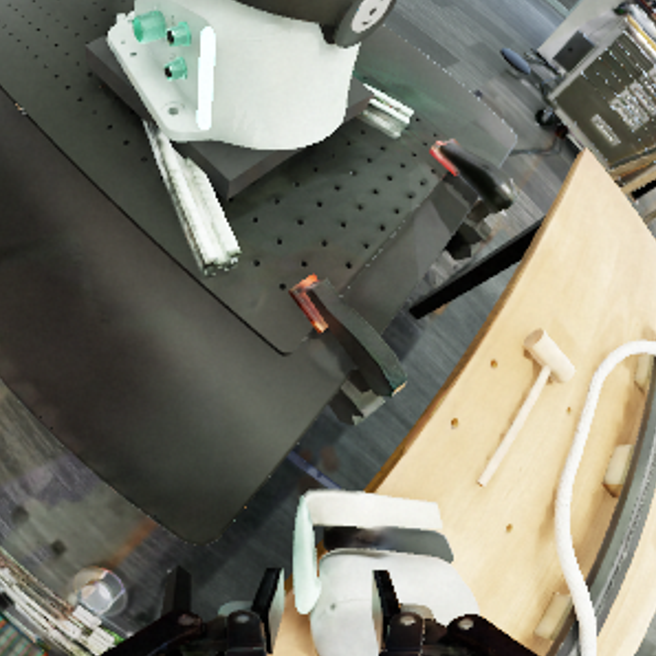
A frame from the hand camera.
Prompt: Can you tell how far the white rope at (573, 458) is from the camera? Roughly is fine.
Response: 38 cm from the camera.

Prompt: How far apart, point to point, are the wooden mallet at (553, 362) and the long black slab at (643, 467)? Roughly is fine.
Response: Straight line: 20 cm.

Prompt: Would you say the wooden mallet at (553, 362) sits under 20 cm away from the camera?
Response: no

